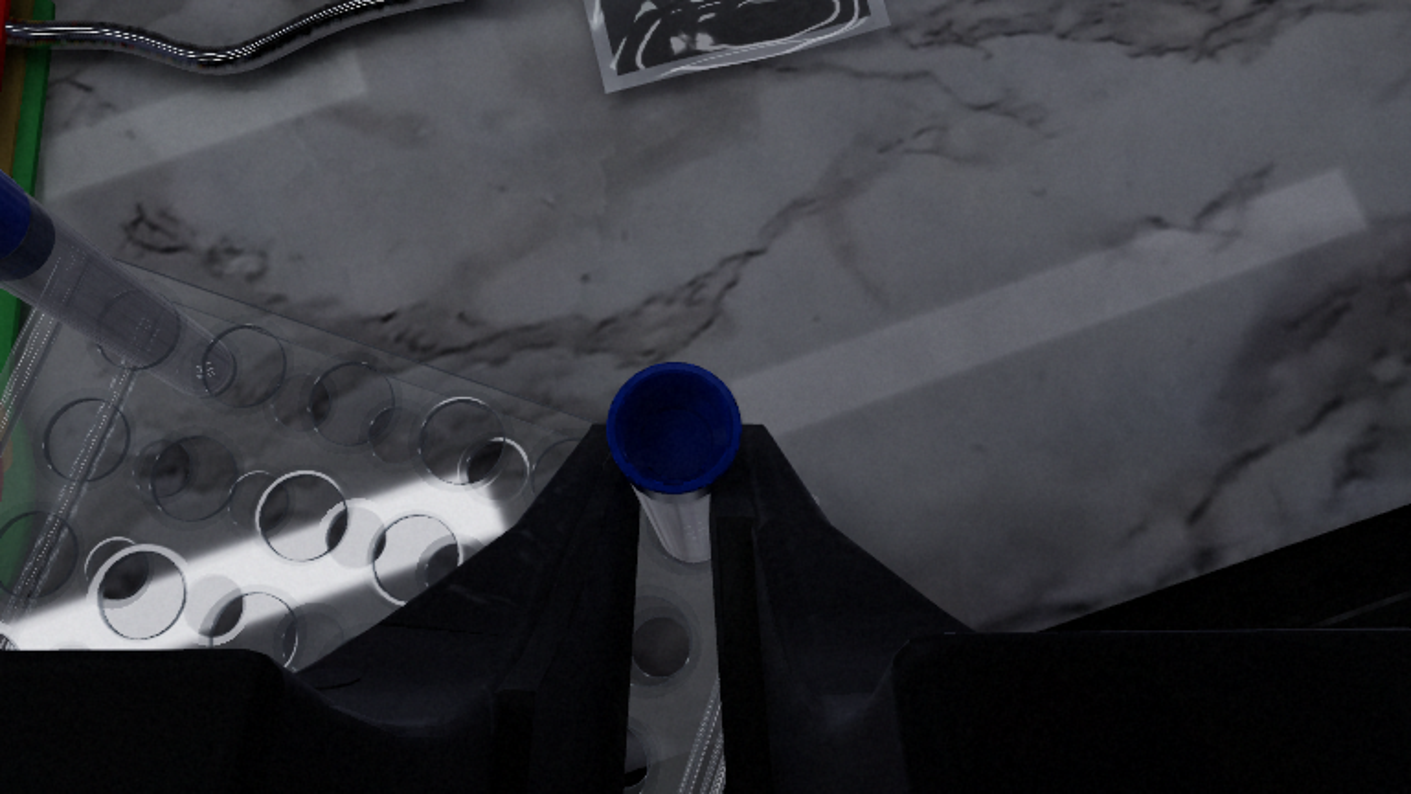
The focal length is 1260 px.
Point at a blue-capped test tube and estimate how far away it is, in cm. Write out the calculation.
Pixel: (129, 320)
Edge pixels: (57, 321), (108, 255)
Size in pixels = sqrt((108 - 57)^2 + (321 - 255)^2) = 83 px
Real size ≈ 1.2 cm
Depth = focal length * real size / size in pixels = 1260 * 1.2 / 83 = 18.2 cm
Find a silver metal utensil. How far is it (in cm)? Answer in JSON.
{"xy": [259, 46], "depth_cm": 24.0}
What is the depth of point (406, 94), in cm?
24.7
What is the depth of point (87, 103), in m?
0.25
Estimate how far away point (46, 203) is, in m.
0.24
